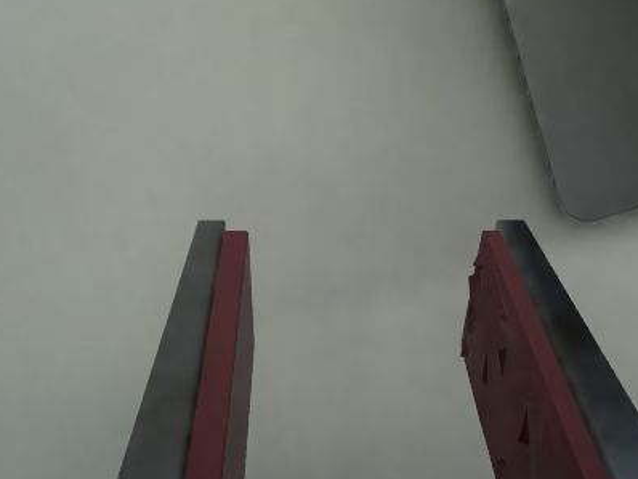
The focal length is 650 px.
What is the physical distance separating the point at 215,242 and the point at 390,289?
129 millimetres

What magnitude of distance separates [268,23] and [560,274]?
119 mm

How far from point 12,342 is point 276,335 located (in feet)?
0.267

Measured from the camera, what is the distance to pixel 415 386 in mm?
206

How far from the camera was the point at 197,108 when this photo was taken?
19.3cm

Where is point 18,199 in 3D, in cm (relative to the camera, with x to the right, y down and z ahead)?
(-9.2, -1.2, 19.4)

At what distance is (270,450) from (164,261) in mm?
67

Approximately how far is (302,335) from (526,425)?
0.137 meters

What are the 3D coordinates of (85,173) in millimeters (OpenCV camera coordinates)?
(-71, -20, 194)

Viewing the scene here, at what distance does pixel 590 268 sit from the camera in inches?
8.02

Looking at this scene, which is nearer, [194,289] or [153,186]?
[194,289]

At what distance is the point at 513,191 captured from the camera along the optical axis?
200mm

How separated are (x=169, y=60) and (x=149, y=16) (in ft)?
0.047

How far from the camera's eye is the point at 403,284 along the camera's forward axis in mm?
202

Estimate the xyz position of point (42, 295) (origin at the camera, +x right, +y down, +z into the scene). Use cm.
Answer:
(-8.5, 1.7, 19.8)

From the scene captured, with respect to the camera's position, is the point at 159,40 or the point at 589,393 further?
the point at 159,40

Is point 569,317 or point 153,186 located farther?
point 153,186

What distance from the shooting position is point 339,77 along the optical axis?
19.4 centimetres

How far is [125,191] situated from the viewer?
195mm

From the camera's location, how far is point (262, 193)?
0.197 metres

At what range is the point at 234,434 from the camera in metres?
0.066
